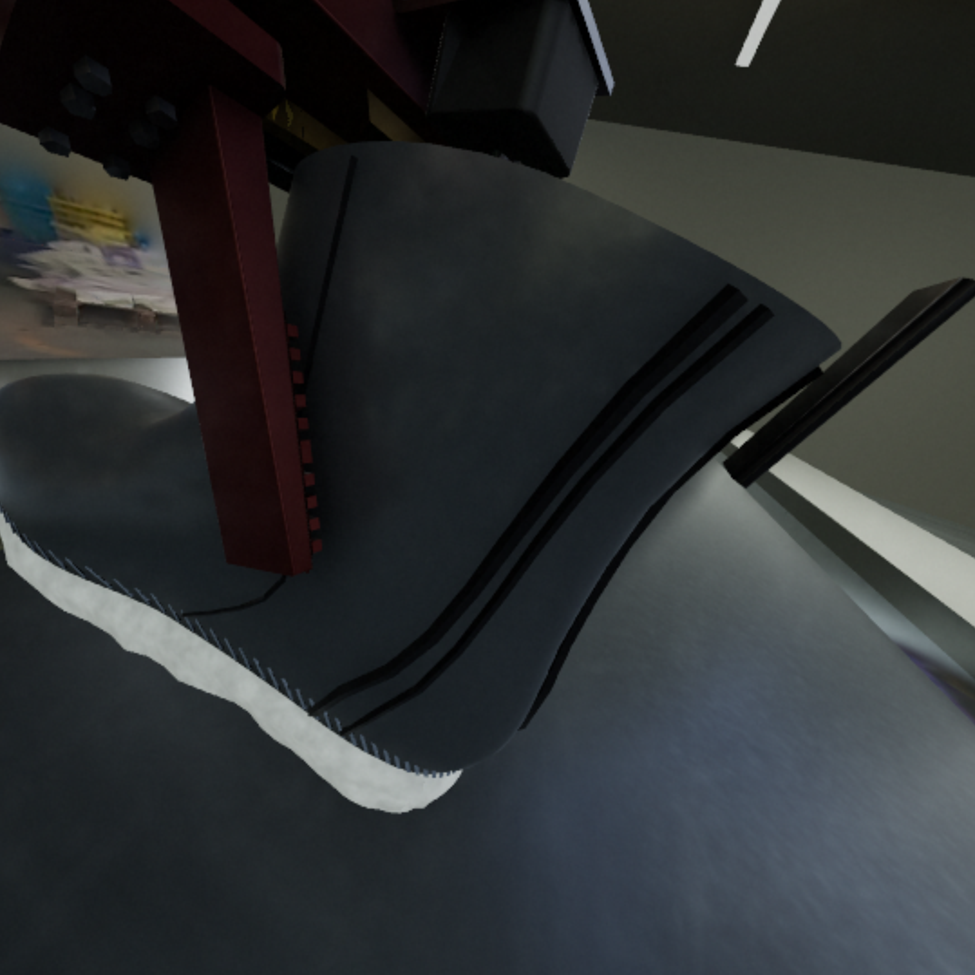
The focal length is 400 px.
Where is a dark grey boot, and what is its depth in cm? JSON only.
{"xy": [438, 293], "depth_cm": 5.8}
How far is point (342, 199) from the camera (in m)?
0.062
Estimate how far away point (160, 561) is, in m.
0.112
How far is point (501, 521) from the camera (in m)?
0.068
